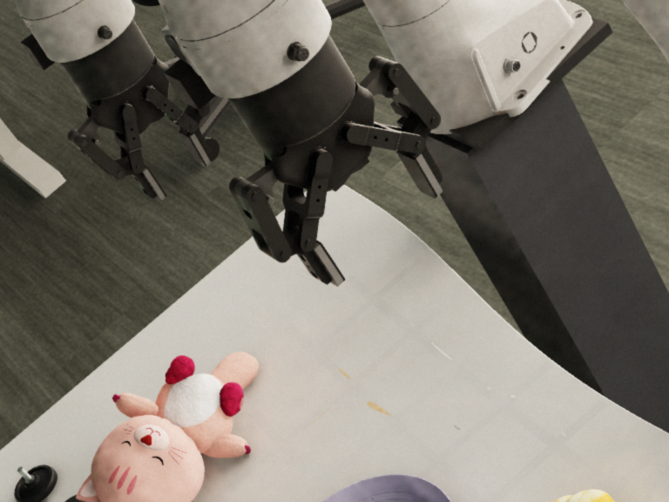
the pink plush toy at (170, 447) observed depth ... 1.5 m.
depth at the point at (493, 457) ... 1.4 m.
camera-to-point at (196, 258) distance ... 3.3 m.
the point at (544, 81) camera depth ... 1.6 m.
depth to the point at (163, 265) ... 3.3 m.
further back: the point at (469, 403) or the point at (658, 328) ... The point at (658, 328).
